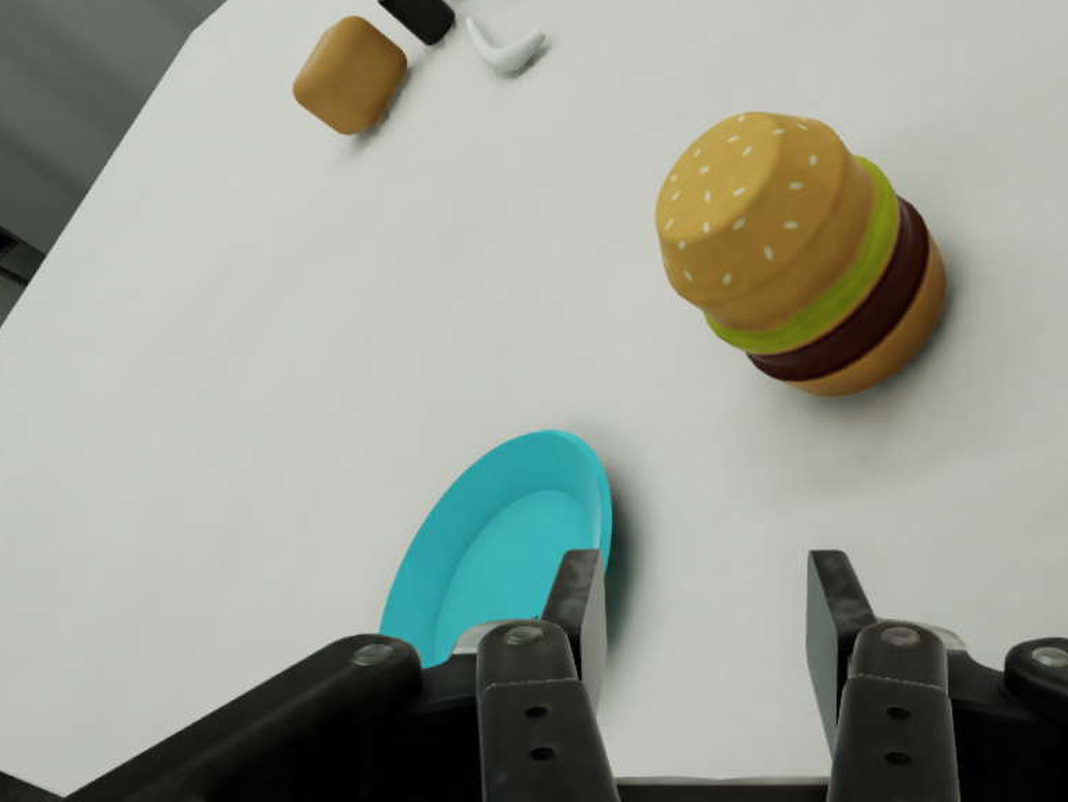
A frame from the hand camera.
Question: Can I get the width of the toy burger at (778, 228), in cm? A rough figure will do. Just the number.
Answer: 7

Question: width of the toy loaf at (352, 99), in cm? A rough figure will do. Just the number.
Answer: 5

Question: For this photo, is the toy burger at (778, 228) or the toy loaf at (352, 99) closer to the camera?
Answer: toy burger

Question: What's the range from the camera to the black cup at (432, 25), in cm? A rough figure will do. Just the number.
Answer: 61

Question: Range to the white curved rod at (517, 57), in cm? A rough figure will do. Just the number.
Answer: 50

